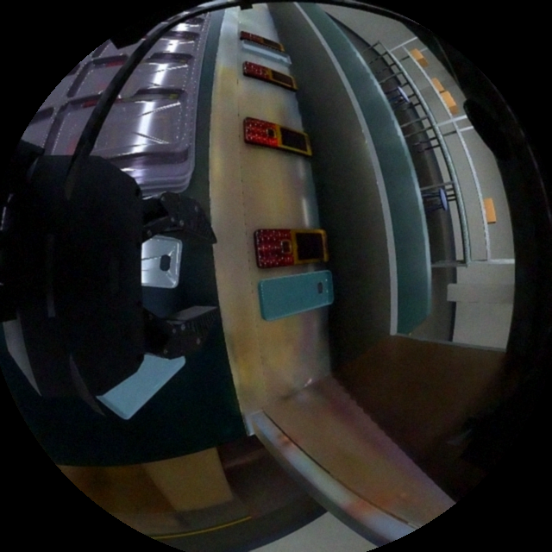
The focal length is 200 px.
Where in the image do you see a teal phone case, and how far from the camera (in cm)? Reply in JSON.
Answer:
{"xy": [275, 303], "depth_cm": 29.3}

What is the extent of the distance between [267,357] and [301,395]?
0.330 ft

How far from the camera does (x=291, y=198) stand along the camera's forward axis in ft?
1.023

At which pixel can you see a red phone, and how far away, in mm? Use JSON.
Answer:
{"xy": [282, 78], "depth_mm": 291}

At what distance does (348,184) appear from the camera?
391 mm

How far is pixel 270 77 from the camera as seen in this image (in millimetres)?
275

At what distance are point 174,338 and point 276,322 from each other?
0.637 feet

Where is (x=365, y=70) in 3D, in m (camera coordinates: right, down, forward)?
(0.489, -1.127, 0.593)

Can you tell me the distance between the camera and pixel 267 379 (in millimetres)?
287

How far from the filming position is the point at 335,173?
37.2cm

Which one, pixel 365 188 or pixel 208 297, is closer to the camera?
pixel 208 297

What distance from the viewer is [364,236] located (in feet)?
1.359

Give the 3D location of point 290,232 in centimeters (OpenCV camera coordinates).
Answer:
(2.1, -6.5, 29.3)

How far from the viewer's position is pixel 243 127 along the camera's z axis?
25.9 centimetres

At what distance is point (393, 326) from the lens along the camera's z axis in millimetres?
498

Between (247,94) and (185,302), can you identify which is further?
(247,94)

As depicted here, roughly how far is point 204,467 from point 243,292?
0.486 metres

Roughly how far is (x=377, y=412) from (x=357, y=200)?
0.418 meters

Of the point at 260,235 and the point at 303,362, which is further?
the point at 303,362
